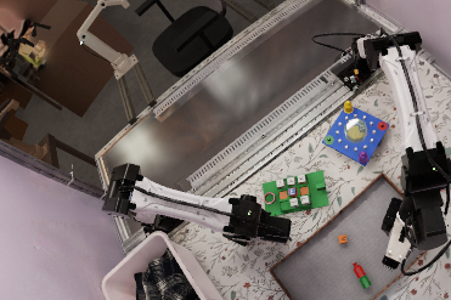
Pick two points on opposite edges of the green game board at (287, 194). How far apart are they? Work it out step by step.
True span ≈ 17.5 cm
Edge pixels: (263, 200), (325, 187)
Span in the image = √((325 - 263)² + (200 - 187)²) = 63 px
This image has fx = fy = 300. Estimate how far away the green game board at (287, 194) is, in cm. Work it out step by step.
Distance from the camera = focal length · true span / span in the image = 300 · 17.5 / 63 = 83.3 cm
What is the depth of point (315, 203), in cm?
78.2
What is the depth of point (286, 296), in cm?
72.0
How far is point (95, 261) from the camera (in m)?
0.78
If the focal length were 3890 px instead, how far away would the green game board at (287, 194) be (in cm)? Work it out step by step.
Distance from the camera = focal length · true span / span in the image = 3890 · 17.5 / 63 = 1080.6 cm
